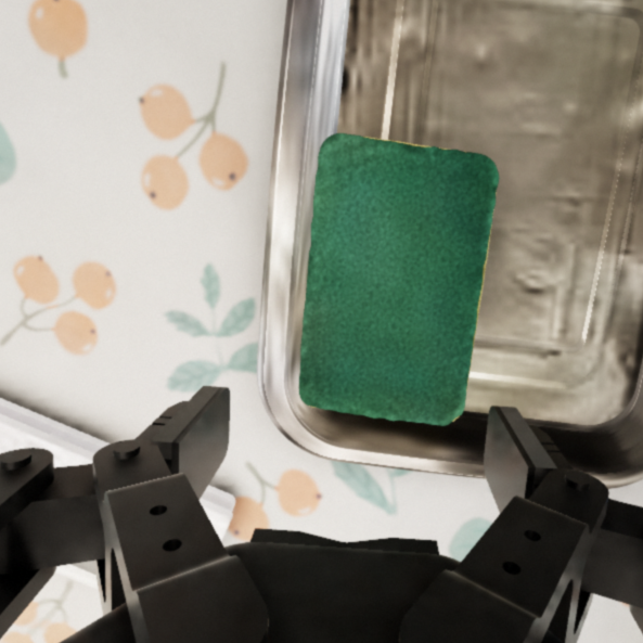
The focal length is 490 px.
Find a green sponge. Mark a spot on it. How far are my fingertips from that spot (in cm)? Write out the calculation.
Where the fingertips would meet: at (358, 424), depth ≈ 15.0 cm
Green sponge: at (388, 238), depth ≈ 18.5 cm
Ahead = object depth - fingertip depth = 18.5 - 15.0 = 3.5 cm
Right of the fingertips ≈ 1.0 cm
Down from the fingertips ≈ -5.9 cm
Distance = √(ahead² + right² + down²) = √(3.5² + 1.0² + (-5.9)²) = 6.9 cm
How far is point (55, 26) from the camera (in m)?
0.205
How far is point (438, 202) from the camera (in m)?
0.183
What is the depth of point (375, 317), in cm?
19.0
